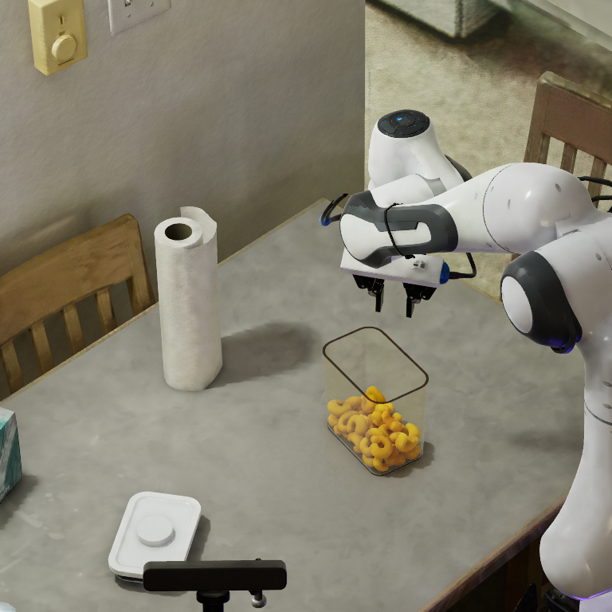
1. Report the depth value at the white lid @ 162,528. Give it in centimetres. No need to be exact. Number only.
335
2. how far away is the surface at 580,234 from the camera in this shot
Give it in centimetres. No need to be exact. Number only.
273
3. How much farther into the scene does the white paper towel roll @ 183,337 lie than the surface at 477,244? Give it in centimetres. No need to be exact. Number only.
68
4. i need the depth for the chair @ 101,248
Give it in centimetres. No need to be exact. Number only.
372
